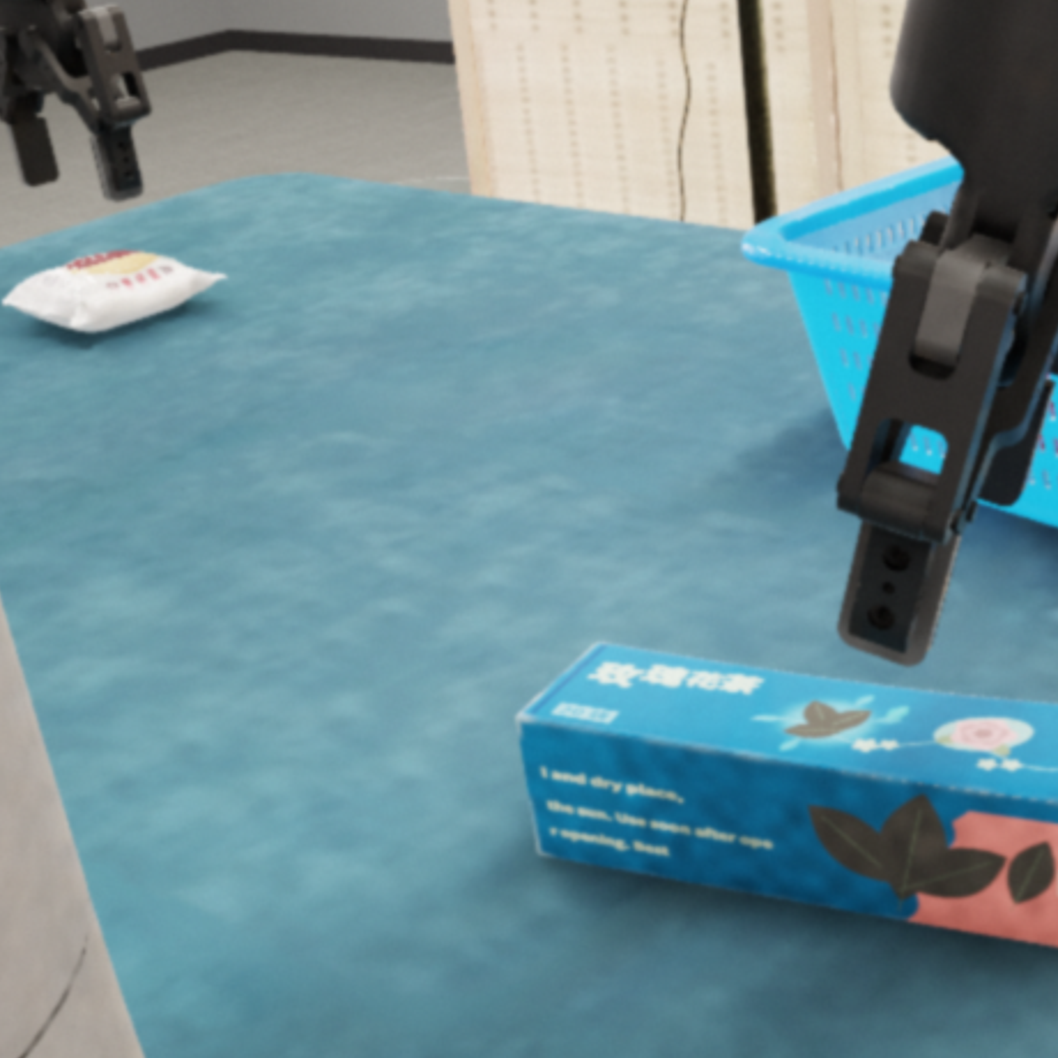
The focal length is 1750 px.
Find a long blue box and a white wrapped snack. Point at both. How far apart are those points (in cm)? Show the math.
Long blue box: at (854, 824), depth ≈ 47.1 cm
White wrapped snack: at (63, 293), depth ≈ 101.7 cm
Gap in the image plane ≈ 48.2 cm
Depth gap = 101.7 - 47.1 = 54.6 cm
Distance = √(gap in the image plane² + depth gap²) = √(48.2² + 54.6²) = 72.8 cm
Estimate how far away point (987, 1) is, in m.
0.348
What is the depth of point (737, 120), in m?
1.811
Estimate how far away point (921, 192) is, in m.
0.782
